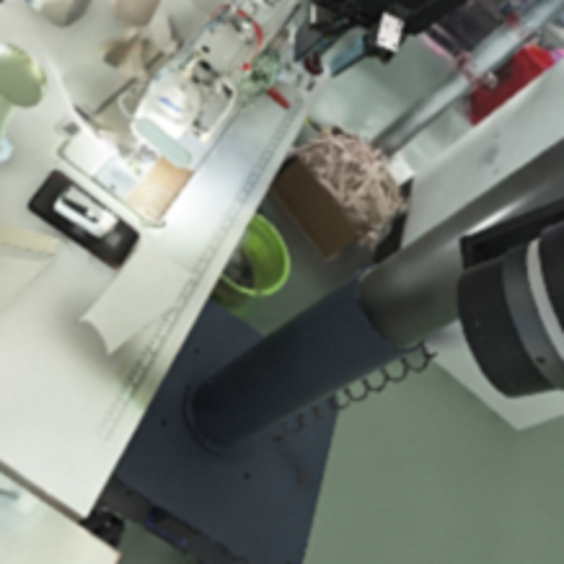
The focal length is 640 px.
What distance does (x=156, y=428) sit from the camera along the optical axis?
138.9 centimetres

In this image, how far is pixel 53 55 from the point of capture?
979 millimetres

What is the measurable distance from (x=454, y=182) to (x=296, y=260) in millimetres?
621

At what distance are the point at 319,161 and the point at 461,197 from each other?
503mm

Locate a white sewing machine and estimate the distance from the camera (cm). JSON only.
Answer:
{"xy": [247, 6], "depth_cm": 97.4}

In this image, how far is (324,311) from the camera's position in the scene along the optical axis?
1.11 m

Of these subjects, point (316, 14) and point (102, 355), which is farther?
point (102, 355)

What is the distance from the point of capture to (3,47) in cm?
70.9

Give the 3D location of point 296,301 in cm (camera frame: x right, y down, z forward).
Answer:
(4.5, 4.8, 214.6)

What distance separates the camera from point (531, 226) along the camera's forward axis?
1.181 feet

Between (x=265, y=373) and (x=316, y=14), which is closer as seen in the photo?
(x=316, y=14)

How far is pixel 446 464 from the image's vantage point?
2218 mm

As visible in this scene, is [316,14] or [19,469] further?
[19,469]

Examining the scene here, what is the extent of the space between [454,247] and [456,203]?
4.333ft

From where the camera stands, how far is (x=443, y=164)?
2.37 m

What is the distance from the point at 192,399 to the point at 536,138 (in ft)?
4.26

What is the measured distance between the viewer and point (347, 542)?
1.87 metres

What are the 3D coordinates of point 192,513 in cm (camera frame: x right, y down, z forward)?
(-18.0, 44.4, 136.2)
